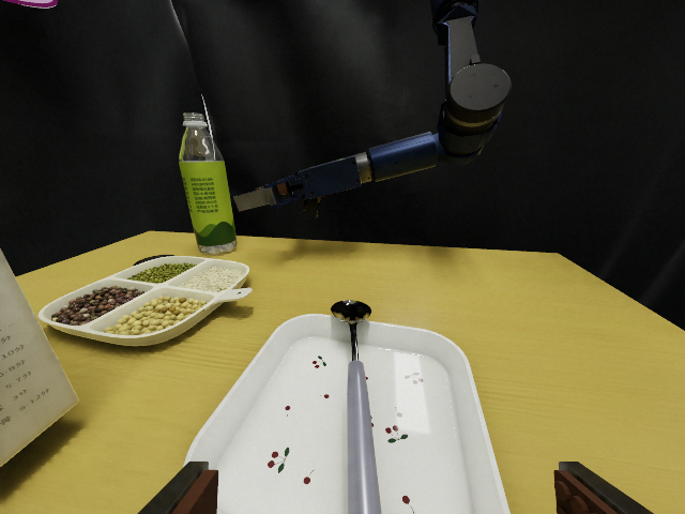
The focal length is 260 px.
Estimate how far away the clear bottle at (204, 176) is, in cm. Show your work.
Physical span ≈ 20.5 cm
Edge pixels: (190, 112), (221, 251)
Apparent span = sqrt((221 - 190)^2 + (251 - 112)^2) = 142 px
Distance = focal length * physical span / apparent span = 260 * 20.5 / 142 = 37.5 cm
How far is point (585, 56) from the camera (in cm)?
70.5
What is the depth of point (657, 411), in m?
0.178
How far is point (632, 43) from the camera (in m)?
0.683
